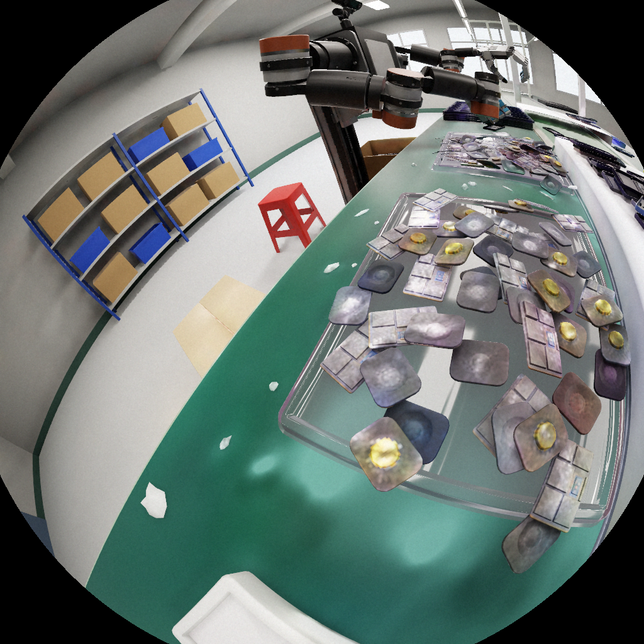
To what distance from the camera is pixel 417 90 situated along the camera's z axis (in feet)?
1.121

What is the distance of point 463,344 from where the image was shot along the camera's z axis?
177 millimetres

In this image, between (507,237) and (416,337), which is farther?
(507,237)

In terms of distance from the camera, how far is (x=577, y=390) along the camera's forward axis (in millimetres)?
113

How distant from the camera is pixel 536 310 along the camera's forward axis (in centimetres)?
15.6

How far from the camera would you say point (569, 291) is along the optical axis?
0.158m

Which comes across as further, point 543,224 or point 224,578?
point 543,224

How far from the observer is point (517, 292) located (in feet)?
0.552

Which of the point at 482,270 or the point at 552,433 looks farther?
the point at 482,270

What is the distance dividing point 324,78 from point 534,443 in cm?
70.8

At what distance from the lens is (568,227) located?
192 mm

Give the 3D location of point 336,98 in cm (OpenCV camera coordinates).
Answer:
(3.3, -52.5, 40.7)

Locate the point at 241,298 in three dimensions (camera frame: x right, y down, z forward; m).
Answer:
(-0.346, -0.102, 1.020)

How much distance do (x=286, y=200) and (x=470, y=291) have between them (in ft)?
5.229

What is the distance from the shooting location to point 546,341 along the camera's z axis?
140mm

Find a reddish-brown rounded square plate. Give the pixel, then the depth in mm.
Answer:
(573, 393), 114 mm

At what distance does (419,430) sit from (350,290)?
5.95 inches

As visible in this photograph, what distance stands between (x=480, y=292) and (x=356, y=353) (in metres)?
0.125

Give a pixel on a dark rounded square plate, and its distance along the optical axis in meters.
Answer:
[385, 275], 0.243 meters

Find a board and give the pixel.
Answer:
[435, 280]
